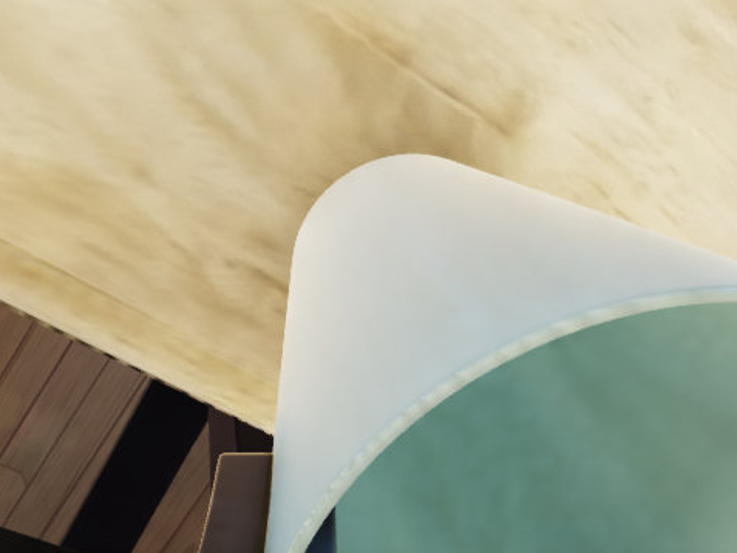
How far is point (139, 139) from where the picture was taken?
22 centimetres.

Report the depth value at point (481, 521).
Somewhere near 18 centimetres.

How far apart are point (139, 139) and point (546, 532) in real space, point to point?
Roughly 13 centimetres.

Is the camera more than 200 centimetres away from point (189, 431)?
Nope.

